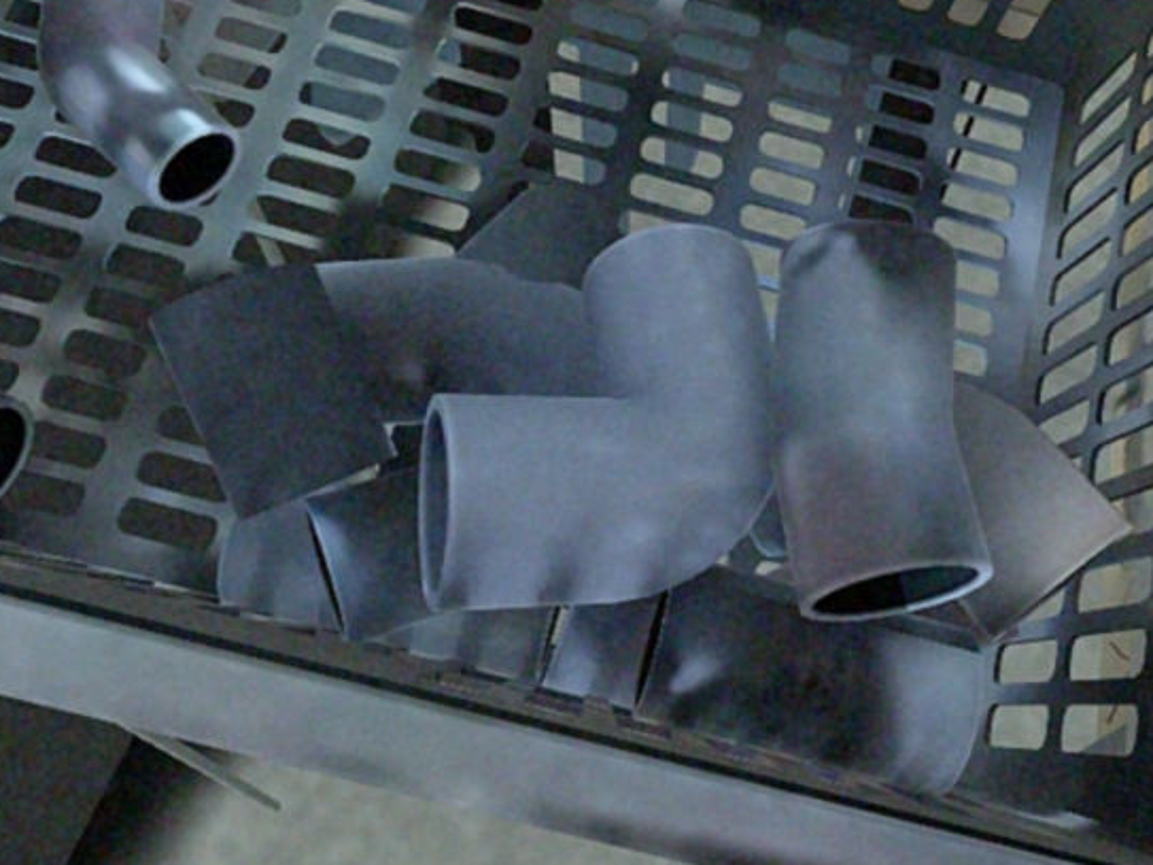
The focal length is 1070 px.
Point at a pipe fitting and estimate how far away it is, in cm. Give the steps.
Pixel: (854, 370)
Edge pixels: (848, 221), (893, 614)
Span in pixels = sqrt((893 - 848)^2 + (614 - 221)^2) = 396 px
True span ≈ 9.4 cm
Distance = focal length * true span / span in pixels = 1070 * 9.4 / 396 = 25.4 cm
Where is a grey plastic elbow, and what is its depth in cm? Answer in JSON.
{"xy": [555, 519], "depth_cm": 22.0}
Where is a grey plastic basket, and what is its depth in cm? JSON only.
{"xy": [109, 615], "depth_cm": 16.3}
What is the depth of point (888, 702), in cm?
25.1
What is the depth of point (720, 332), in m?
0.257
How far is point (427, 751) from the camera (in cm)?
15.9
